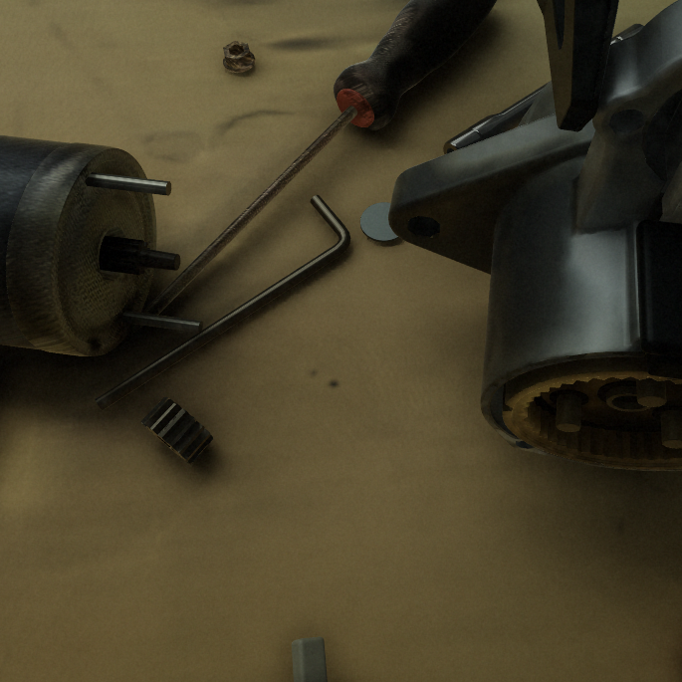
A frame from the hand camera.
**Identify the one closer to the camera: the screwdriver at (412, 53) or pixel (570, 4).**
pixel (570, 4)

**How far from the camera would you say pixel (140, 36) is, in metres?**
0.320

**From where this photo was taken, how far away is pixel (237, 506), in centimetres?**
21.4

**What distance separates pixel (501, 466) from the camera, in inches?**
8.4

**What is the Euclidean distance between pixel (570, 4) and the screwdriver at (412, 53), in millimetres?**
171

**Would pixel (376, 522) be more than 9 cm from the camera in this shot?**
Yes

